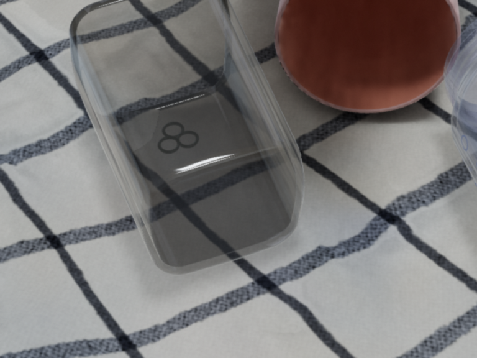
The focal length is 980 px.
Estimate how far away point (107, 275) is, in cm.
36.2
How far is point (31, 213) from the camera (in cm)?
38.0
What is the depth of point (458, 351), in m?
0.333
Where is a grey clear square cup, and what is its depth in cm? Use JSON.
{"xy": [171, 155], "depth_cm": 31.9}
